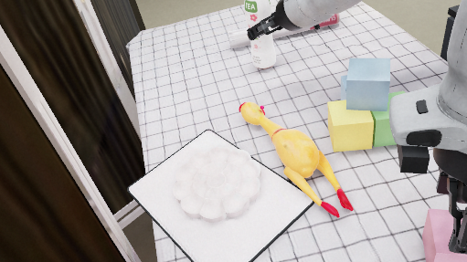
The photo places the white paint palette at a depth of seventy-eight centimetres.
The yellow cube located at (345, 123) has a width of nine centimetres.
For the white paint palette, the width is eighteen centimetres.
